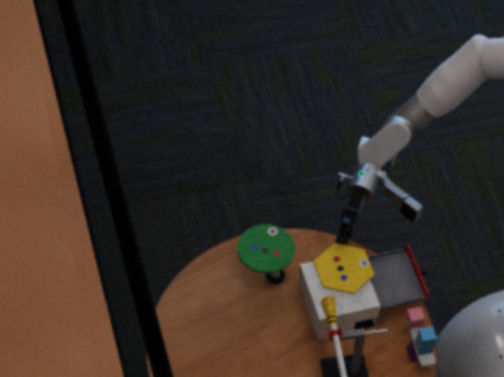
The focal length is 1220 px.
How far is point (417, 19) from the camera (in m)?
4.192
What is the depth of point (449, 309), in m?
3.542
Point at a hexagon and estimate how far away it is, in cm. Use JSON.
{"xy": [334, 268], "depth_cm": 252.2}
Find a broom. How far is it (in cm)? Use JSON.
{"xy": [328, 306], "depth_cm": 235.3}
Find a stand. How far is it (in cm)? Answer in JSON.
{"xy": [360, 370], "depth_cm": 248.4}
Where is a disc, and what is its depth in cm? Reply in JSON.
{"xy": [264, 255], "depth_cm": 252.0}
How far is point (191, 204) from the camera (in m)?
3.621
